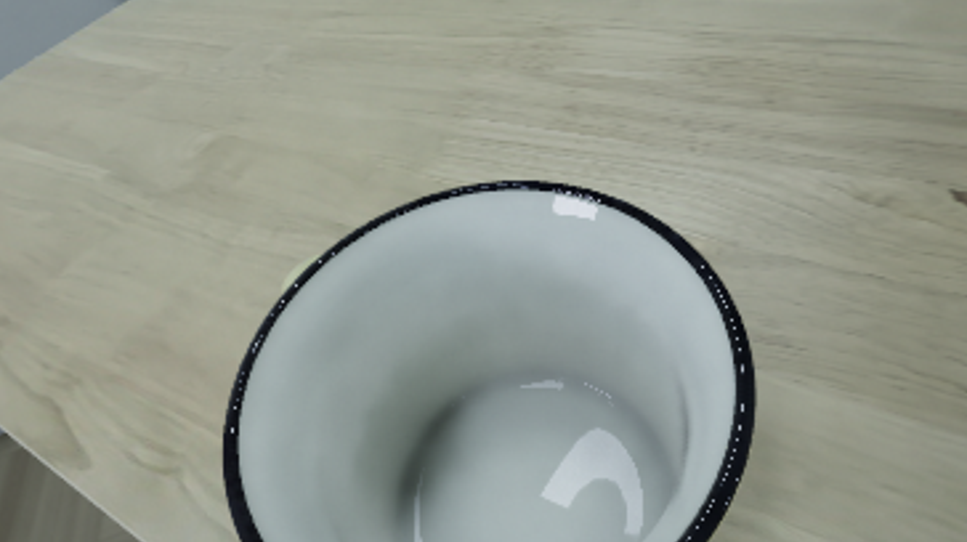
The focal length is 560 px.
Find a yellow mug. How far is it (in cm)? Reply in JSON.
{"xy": [604, 442], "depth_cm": 16.5}
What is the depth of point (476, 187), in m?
0.131
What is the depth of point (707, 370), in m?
0.097
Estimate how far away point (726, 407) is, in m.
0.088
